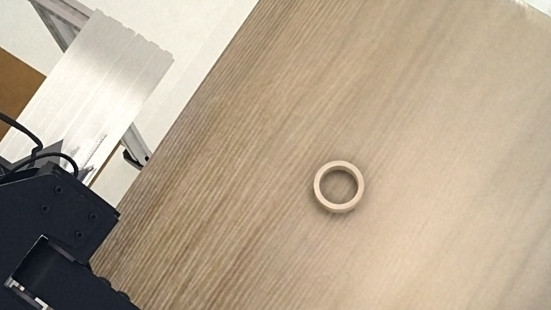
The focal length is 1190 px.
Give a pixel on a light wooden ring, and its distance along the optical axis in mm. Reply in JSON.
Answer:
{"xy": [360, 179], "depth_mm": 967}

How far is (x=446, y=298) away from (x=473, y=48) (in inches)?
8.36

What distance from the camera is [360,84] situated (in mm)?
1002

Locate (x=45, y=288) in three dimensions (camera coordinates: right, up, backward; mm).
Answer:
(-123, -71, -639)

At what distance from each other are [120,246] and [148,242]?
0.023 m

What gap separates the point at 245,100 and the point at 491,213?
223 mm

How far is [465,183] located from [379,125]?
86 millimetres

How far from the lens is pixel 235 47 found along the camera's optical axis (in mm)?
1013

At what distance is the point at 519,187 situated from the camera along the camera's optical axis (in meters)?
0.977

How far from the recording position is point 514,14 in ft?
3.319

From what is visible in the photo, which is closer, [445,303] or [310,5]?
[445,303]

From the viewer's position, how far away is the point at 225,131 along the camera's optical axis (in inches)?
39.22

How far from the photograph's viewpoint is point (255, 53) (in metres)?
1.011

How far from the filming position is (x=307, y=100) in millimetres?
1000

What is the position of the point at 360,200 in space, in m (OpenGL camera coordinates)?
(0.070, -0.037, -0.979)

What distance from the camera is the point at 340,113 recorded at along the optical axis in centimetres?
99.7
